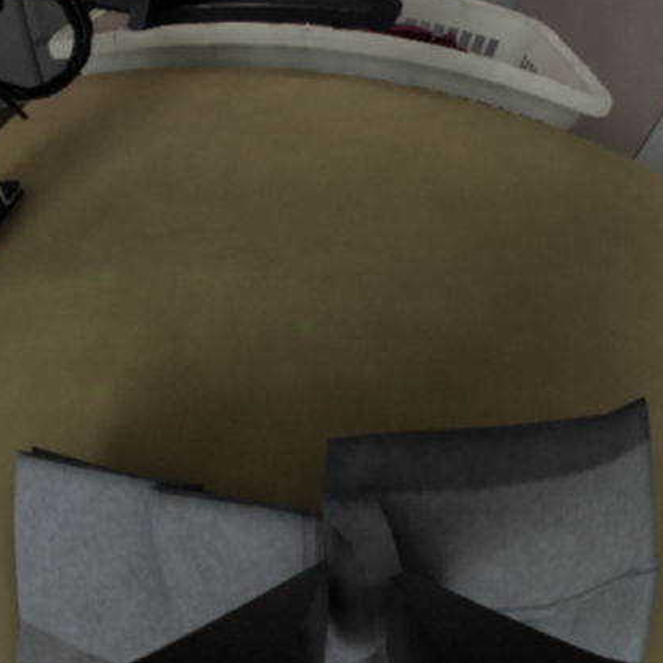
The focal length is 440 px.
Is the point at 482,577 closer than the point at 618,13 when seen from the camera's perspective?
Yes

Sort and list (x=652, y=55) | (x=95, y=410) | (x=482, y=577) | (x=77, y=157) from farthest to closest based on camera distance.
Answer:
(x=652, y=55)
(x=77, y=157)
(x=95, y=410)
(x=482, y=577)

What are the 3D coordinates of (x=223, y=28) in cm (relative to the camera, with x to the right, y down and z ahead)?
(-9.9, -28.6, 33.7)

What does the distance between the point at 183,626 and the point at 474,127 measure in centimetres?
39.5

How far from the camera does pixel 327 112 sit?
12.84 inches

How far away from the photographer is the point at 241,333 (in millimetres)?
202

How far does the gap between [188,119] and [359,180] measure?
15.2 cm

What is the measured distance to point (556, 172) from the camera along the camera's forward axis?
0.322 metres

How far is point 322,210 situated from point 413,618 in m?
0.230

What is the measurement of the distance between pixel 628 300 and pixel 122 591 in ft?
1.043

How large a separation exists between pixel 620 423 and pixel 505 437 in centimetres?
4.1

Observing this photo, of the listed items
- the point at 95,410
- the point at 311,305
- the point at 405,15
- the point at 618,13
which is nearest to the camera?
the point at 95,410

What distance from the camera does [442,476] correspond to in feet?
0.318

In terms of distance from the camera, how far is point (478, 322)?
219 mm

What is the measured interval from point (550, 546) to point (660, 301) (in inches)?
9.68

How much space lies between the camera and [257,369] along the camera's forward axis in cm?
19.2

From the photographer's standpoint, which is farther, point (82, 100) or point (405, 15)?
point (405, 15)

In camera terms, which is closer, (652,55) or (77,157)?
(77,157)

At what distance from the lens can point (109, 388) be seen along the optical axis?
0.181 metres

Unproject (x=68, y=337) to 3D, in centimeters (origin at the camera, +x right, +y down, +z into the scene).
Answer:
(-13.1, -0.2, 19.4)

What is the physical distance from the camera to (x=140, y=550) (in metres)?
0.120

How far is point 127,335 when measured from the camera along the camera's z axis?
19.7 cm

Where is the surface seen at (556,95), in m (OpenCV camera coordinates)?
(0.210, -0.237, 0.347)
